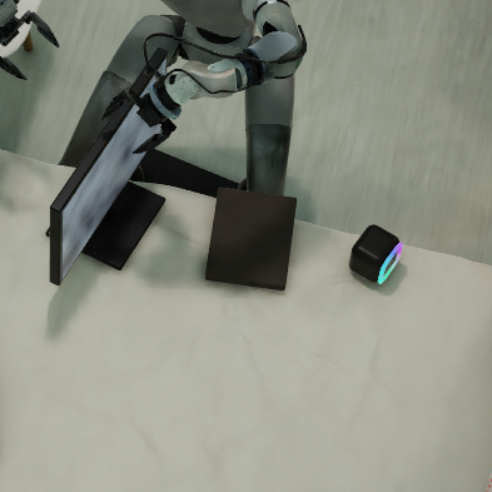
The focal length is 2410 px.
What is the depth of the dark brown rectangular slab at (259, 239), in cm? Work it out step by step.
Physical span ≈ 15.0 cm
Edges: (211, 233), (291, 244)
Span in the image = √((291 − 211)² + (244 − 233)²) = 81 px
Depth = focal length × physical span ÷ span in the image = 2410 × 15.0 ÷ 81 = 446.3 cm
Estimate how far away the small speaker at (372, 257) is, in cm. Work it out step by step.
Physical span ≈ 9.6 cm
Edges: (362, 276), (388, 231)
Span in the image = √((388 − 362)² + (276 − 231)²) = 52 px
Depth = focal length × physical span ÷ span in the image = 2410 × 9.6 ÷ 52 = 444.9 cm
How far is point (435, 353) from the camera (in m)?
4.392
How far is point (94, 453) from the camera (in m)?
4.237
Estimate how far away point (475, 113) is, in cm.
525.1
